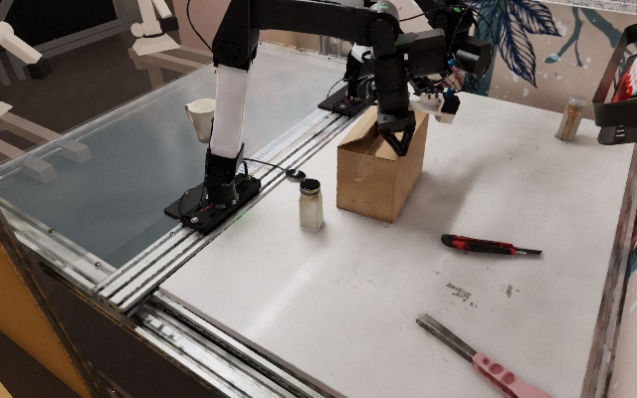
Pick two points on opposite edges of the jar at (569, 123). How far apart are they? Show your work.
Physical size ≈ 10.1 cm
Edge pixels: (562, 142), (576, 106)
Size in pixels = √((576 − 562)² + (142 − 106)²) = 39 px
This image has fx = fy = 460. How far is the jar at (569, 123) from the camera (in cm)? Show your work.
Distance from the camera = focal length × physical size ÷ size in pixels = 460 × 10.1 ÷ 39 = 119.1 cm
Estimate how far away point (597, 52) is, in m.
1.295
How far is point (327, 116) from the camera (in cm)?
137.6
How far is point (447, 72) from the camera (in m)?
0.778
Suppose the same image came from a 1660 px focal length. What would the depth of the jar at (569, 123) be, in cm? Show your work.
Distance from the camera = focal length × physical size ÷ size in pixels = 1660 × 10.1 ÷ 39 = 429.9 cm
